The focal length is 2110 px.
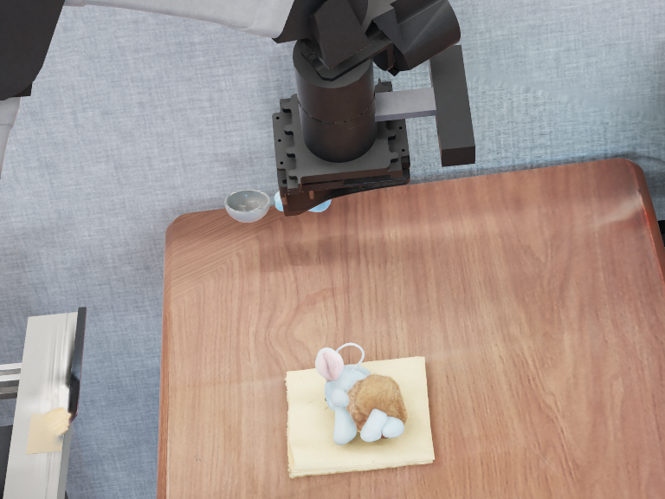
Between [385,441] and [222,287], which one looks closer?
[385,441]

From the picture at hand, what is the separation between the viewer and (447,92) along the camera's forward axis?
5.148 ft

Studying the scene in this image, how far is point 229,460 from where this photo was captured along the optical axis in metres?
1.531

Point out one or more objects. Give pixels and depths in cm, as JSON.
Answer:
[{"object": "scoop", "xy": [255, 199], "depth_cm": 169.1}]

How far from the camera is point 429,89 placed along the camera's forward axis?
61.88 inches

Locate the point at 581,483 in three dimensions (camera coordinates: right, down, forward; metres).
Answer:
(0.173, 0.163, 1.468)

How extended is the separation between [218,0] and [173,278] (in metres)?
0.347

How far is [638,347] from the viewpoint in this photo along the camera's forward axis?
1562 millimetres

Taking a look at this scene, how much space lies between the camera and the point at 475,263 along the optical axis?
1.657m

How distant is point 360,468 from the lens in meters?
1.504

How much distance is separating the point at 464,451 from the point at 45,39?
429mm

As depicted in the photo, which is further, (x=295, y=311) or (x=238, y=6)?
(x=295, y=311)

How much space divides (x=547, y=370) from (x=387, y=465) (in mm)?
147

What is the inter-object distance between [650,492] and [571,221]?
297mm

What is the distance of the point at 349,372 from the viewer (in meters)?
1.533

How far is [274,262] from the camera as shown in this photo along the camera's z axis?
1.690 metres

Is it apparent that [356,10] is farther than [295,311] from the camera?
No

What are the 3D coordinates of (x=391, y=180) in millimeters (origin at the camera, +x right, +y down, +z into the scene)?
(45, -52, 1600)
